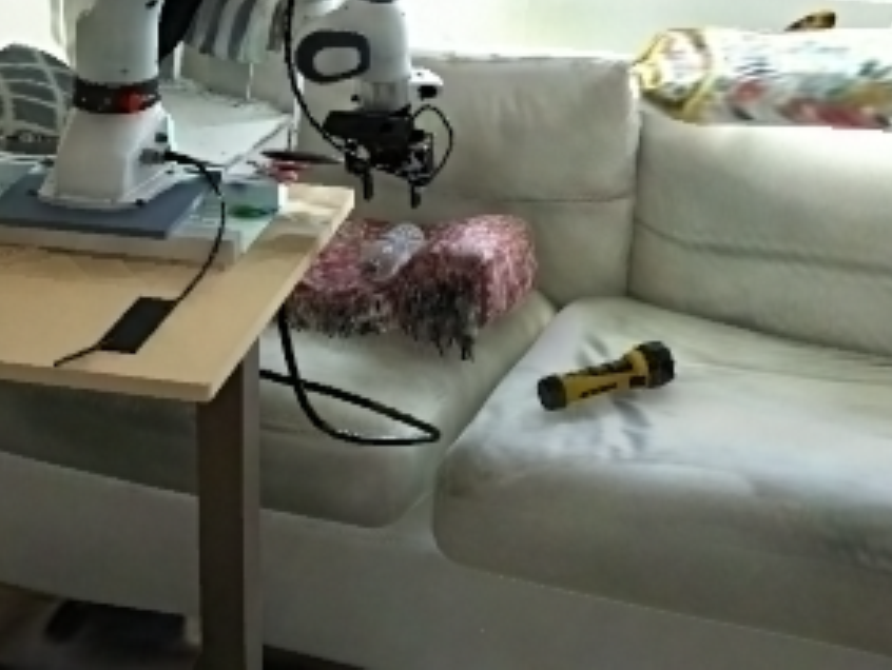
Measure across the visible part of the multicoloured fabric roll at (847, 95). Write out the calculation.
True size ≈ 17.9 cm
Endpoints: (846, 141), (851, 28)
Size in pixels = √((851 − 846)² + (141 − 28)²) = 113 px
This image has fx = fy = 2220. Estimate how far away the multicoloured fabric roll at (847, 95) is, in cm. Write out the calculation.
Distance = focal length × true size / size in pixels = 2220 × 17.9 / 113 = 351.7 cm
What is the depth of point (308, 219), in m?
3.02
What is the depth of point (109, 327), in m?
2.65
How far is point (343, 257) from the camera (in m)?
3.59
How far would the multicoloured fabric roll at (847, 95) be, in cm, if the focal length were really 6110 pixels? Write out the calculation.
Distance = focal length × true size / size in pixels = 6110 × 17.9 / 113 = 967.9 cm
